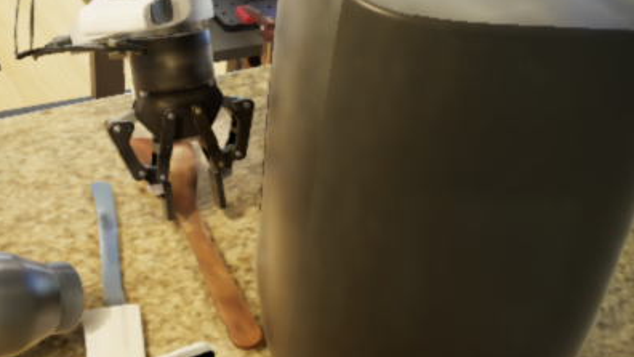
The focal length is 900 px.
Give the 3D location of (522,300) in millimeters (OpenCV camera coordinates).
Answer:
(143, 85, 620)

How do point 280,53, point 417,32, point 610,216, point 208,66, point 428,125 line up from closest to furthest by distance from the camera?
point 417,32 → point 428,125 → point 610,216 → point 280,53 → point 208,66

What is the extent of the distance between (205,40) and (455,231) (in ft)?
1.111

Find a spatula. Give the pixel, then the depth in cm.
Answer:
(120, 341), 73.0 cm

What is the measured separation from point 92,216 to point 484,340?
1.354 ft

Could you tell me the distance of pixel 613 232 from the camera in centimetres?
60.8

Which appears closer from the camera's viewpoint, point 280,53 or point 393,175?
point 393,175

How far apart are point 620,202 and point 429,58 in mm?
185

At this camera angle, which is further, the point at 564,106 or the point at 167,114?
the point at 167,114

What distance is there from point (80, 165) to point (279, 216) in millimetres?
339

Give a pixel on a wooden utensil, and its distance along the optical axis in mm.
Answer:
(191, 221), 857 mm

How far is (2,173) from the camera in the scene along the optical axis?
90.4cm

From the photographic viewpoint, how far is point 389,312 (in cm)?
61.2

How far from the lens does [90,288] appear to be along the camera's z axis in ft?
2.584

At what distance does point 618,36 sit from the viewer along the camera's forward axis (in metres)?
0.504

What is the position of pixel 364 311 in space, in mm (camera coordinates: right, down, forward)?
(32, 91, 613)

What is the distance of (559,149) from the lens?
1.794 ft

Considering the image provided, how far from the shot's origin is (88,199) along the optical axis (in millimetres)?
886

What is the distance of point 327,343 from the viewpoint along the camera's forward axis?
641 millimetres
